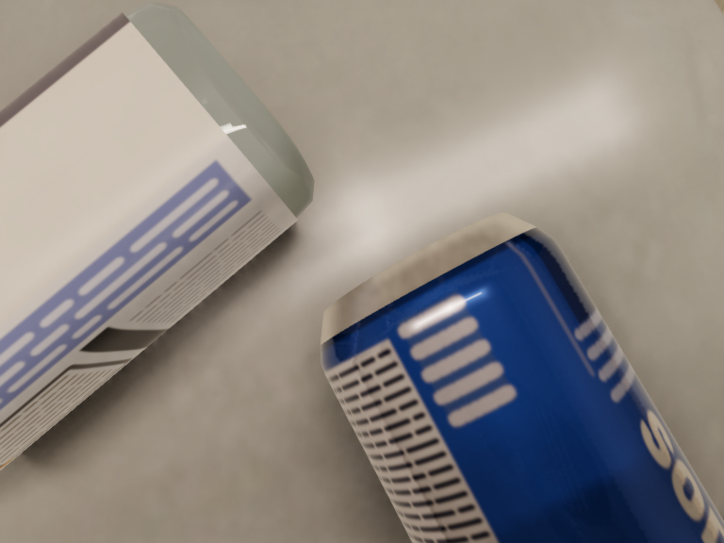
Which is more close to camera, the spot at pixel 259,53 or the spot at pixel 483,441? -> The spot at pixel 483,441, by the look of it.
Depth reading at the spot at pixel 482,486? In inches, please. -> I'd estimate 4.1 inches.
Please identify which of the spot at pixel 534,500 and the spot at pixel 722,404 is nearest the camera. -> It looks like the spot at pixel 534,500 is nearer.
The spot at pixel 386,231: less than 4 inches from camera? Yes or no? -> No.
Is the spot at pixel 212,460 more than 14 inches from where the picture was taken? Yes or no? -> No.
